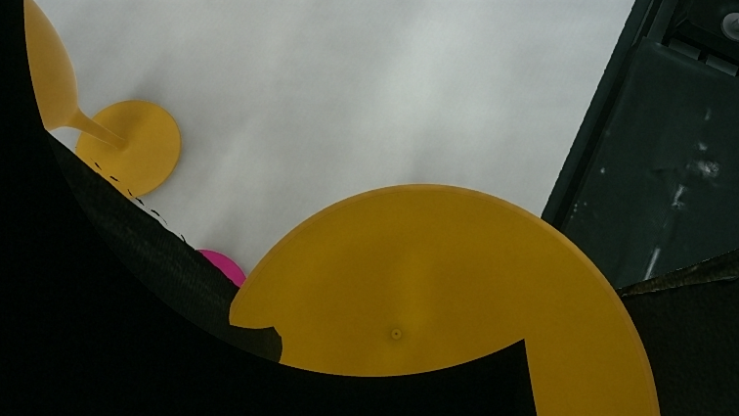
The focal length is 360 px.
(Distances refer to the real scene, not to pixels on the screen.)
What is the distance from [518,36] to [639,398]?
27.8 cm

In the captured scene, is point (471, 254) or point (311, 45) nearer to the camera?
point (471, 254)

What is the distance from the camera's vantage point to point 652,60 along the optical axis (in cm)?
27.9

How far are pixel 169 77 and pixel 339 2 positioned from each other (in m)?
0.142

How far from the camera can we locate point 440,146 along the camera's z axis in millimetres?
262

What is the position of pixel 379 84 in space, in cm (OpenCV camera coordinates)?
(0.8, -9.2, 27.2)

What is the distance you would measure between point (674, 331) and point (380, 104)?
0.766 ft

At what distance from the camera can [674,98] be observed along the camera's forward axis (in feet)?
0.893

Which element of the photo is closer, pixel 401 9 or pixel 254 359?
pixel 254 359

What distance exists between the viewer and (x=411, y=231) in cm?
11.3

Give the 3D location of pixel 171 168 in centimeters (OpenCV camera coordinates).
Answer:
(-13.9, -2.8, 25.7)

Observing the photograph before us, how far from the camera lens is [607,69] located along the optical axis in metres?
0.296

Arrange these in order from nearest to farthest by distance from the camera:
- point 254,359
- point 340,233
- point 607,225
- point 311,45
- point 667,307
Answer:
point 254,359
point 667,307
point 340,233
point 607,225
point 311,45

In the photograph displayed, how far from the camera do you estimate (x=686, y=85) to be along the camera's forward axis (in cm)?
27.4

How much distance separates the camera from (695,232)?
0.826 feet

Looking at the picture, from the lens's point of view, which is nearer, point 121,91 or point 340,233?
point 340,233

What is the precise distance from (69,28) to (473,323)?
0.358 meters

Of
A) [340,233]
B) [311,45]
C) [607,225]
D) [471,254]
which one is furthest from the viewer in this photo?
[311,45]

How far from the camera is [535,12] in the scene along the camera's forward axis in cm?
28.4

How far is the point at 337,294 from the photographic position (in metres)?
0.140

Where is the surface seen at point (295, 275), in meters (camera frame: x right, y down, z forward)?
(-0.019, 0.017, 0.094)

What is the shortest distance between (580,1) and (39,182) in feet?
1.191
